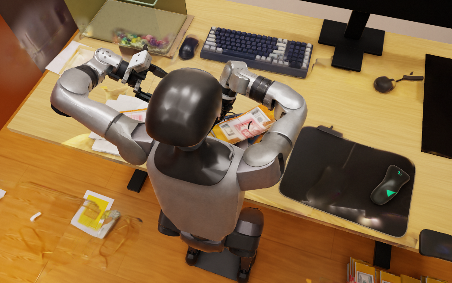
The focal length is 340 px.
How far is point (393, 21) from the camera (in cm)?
197.1
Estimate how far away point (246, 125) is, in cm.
103.1
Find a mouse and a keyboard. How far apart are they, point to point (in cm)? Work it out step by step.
Mouse: pixel (385, 82), depth ≈ 114.3 cm
Keyboard: pixel (267, 50), depth ≈ 123.6 cm
Offset in the image plane ≈ 40.2 cm
Depth offset = 123.6 - 114.3 = 9.3 cm
Distance = √(offset in the image plane² + depth offset²) = √(40.2² + 9.3²) = 41.3 cm
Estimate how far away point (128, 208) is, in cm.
178.4
